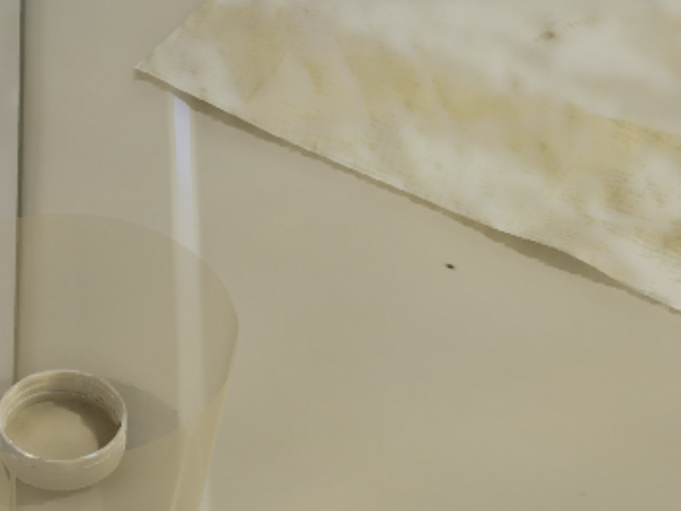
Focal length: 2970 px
Camera-wise, the spot at pixel x=317, y=506 or the spot at pixel x=631, y=71, which is closer?
Answer:
the spot at pixel x=317, y=506
How far into the scene is the spot at pixel x=535, y=357, counting from the camera?
Answer:
80.7 centimeters
need distance the spot at pixel x=631, y=71 to the spot at pixel x=529, y=439
Answer:
15.2 centimeters
The spot at pixel x=179, y=128 — depth?
Answer:
86.6 centimeters
Find the distance between the spot at pixel x=529, y=439 and the camera.
Answer:
78.5 centimeters
What distance separates the spot at pixel x=535, y=357 from the spot at pixel x=558, y=12?
Answer:
13.9 centimeters
Now find how far the spot at pixel x=317, y=506 is from the spot at pixel x=179, y=128.
Answer:
14.9 centimeters
